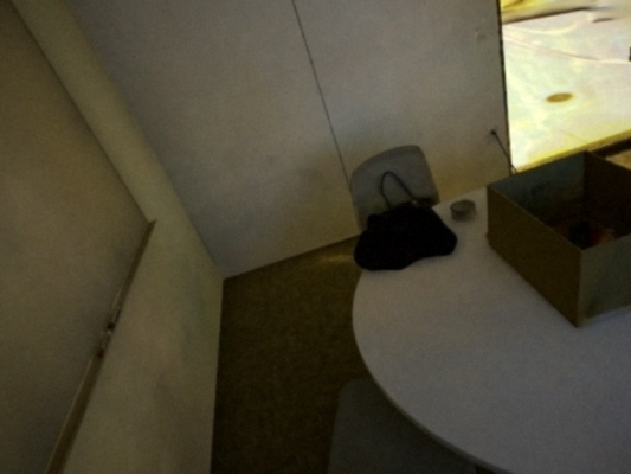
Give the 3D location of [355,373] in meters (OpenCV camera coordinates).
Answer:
(0.218, 0.729, 2.225)

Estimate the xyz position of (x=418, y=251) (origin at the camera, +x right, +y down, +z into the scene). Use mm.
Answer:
(419, 60, 1696)

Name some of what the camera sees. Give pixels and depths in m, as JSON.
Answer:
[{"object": "black clothing", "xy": [429, 237], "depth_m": 1.703}]

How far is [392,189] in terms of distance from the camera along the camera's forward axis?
214.3cm

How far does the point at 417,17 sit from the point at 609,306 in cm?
208.3

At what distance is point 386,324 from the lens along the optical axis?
145.7 cm

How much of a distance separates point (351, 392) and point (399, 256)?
556 mm

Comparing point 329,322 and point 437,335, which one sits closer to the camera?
point 437,335

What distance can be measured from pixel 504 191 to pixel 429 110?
154.7cm

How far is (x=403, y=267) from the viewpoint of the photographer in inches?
66.17

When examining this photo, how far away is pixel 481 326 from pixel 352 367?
1.080 metres

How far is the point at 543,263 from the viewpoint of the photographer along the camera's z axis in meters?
1.282

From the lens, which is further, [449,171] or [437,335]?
[449,171]

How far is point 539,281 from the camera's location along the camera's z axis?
134.0 cm

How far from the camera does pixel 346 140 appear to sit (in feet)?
9.592

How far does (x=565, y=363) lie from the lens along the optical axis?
1142 millimetres

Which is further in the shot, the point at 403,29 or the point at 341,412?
the point at 403,29

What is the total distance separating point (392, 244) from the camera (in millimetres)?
1677
